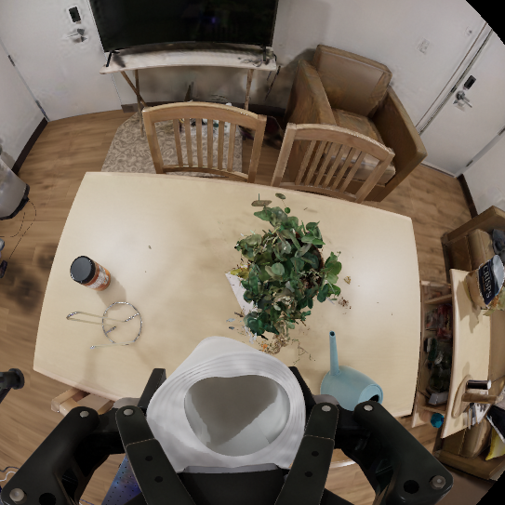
Prompt: How far are the pincers' tips from the green plant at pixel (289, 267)? No need to be exact. Answer in a sentence.
Response: Measured at the fingertips, my distance to the green plant is 43 cm.

